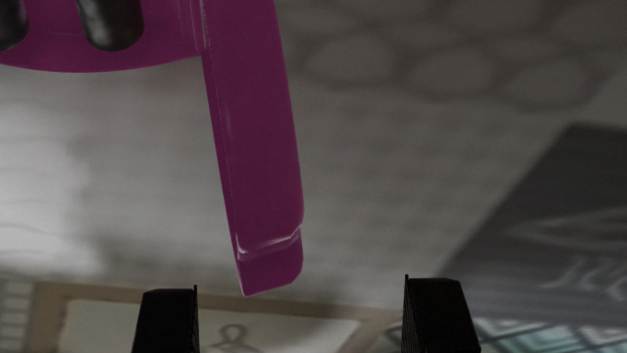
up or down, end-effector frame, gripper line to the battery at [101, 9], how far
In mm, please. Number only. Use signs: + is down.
-29
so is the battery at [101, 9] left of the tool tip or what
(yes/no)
yes
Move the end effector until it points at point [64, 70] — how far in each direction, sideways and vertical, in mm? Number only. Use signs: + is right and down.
(-52, -7)
